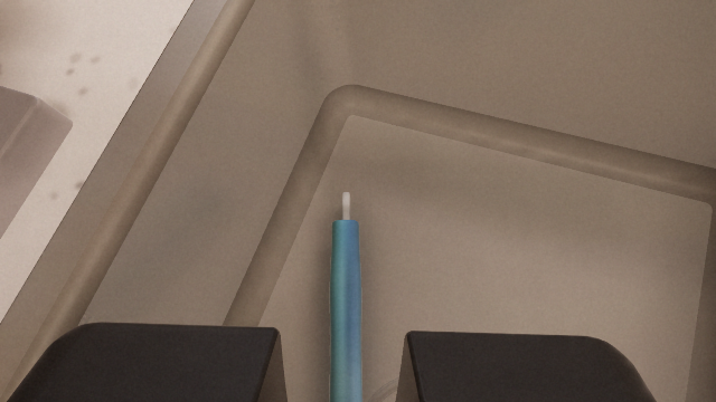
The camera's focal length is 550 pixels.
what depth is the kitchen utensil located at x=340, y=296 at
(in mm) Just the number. 163
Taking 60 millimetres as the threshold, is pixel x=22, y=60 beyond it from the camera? yes
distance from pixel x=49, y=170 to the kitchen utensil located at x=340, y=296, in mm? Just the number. 84
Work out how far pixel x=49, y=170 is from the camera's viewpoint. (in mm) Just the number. 133
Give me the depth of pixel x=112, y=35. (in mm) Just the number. 149
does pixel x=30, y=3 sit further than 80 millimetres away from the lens yes
